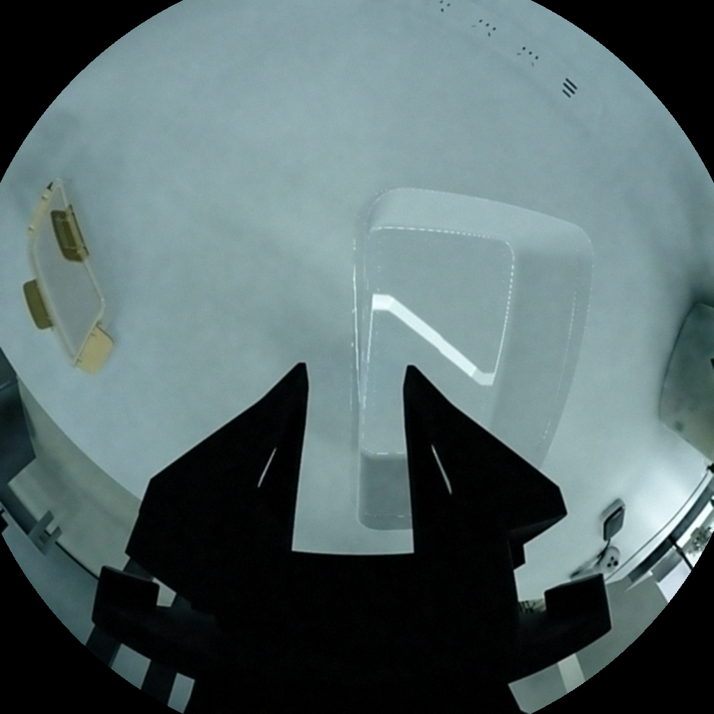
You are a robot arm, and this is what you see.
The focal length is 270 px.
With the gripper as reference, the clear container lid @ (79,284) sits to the left.
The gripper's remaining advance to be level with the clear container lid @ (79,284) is 62 millimeters.
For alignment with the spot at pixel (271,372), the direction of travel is left.
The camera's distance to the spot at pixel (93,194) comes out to 128 millimeters.
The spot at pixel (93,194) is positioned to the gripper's left.
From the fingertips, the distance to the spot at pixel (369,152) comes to 133 millimeters.
